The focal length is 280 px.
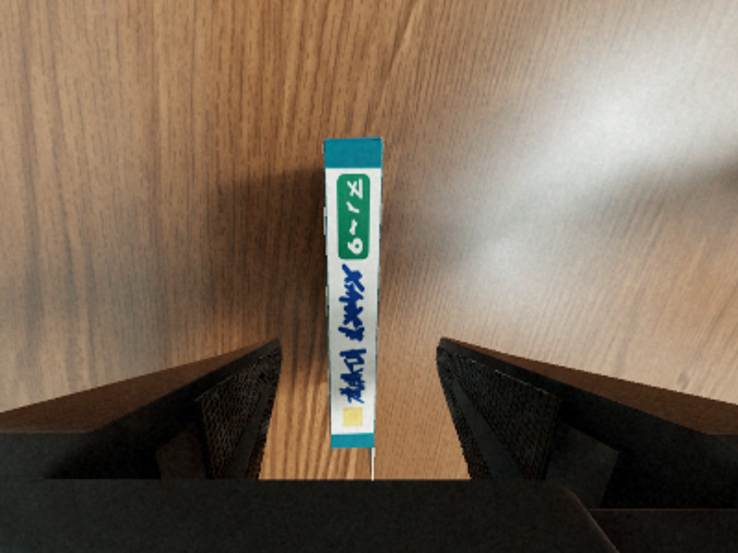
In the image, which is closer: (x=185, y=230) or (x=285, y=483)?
(x=285, y=483)

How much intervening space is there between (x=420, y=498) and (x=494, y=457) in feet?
0.18

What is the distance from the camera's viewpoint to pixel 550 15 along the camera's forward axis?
0.525ft

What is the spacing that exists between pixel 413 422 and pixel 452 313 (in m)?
0.10

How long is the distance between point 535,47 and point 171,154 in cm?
22.0

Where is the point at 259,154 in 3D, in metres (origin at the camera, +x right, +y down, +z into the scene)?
(-0.069, -0.074, 0.158)

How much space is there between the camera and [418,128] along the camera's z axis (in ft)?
0.55

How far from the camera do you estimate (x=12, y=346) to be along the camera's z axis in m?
0.17

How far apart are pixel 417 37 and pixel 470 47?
0.03 meters

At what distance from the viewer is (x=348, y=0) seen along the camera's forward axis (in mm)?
144

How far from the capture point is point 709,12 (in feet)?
0.56

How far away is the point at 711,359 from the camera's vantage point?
245 millimetres

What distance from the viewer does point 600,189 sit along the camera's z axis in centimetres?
19.3

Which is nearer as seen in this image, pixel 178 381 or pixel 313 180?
pixel 178 381

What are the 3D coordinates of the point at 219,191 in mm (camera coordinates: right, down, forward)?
(-97, -54, 161)

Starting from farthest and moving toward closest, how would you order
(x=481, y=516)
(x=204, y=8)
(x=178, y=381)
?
(x=204, y=8) → (x=178, y=381) → (x=481, y=516)

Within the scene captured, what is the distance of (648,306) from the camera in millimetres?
224

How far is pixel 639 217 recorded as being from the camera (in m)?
0.20

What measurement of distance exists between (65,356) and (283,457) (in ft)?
0.59

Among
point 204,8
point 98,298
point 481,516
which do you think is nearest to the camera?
point 481,516

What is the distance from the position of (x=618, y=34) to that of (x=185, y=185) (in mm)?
265

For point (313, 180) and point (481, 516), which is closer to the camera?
point (481, 516)

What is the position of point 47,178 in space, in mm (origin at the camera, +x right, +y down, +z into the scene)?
(-198, -60, 145)
